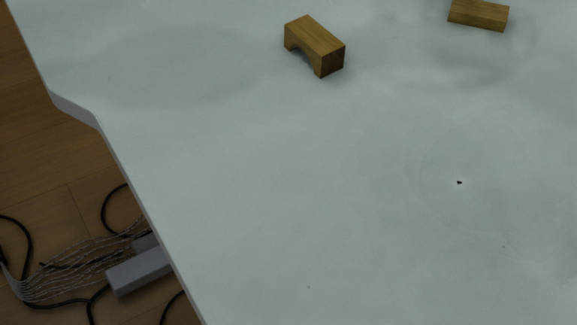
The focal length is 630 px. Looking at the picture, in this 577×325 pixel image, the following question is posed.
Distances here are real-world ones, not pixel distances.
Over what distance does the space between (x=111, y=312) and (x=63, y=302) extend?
3.86 inches

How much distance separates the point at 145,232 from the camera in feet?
4.525

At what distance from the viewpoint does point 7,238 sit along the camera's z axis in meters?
1.382

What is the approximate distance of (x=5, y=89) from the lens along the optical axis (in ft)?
5.535

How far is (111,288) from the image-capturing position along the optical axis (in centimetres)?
128.8

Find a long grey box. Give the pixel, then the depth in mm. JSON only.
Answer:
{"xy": [143, 272], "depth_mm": 1281}

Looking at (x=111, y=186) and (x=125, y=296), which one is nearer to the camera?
(x=125, y=296)

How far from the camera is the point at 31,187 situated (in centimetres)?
147.4

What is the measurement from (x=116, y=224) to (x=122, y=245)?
60mm

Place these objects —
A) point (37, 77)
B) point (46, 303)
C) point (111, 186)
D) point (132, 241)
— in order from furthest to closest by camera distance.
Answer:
point (37, 77) > point (111, 186) > point (132, 241) > point (46, 303)

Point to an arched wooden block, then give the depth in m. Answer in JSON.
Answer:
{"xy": [313, 45], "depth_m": 0.585}

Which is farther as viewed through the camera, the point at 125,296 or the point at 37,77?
the point at 37,77

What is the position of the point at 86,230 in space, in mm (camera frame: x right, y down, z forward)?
(-450, 151, 1398)

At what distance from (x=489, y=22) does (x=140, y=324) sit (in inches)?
36.19

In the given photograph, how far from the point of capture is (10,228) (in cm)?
140.0

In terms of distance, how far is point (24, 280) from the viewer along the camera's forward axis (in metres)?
1.303

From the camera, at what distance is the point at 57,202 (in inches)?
56.94

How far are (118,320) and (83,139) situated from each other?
20.32 inches

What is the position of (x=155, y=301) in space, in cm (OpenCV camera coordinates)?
(-27.2, 28.4, 128.8)
